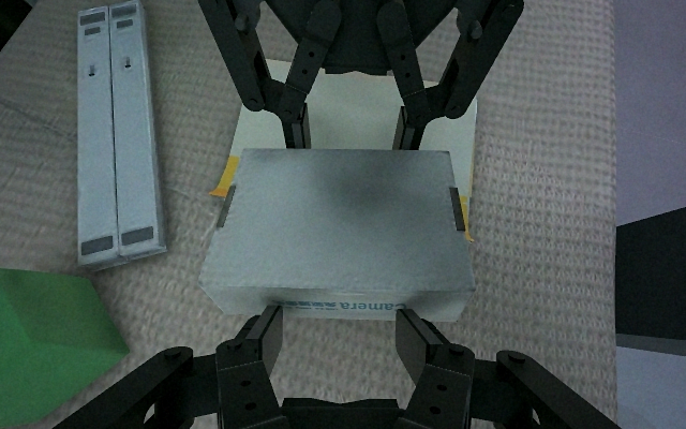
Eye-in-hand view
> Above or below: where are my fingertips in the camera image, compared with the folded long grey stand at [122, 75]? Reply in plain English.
In the camera image, the fingertips are below the folded long grey stand at [122, 75].
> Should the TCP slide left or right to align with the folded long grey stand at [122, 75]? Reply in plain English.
The folded long grey stand lies to the gripper's left.
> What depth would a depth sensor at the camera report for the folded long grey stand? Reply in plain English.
The folded long grey stand appears at a camera distance of 26.9 centimeters.
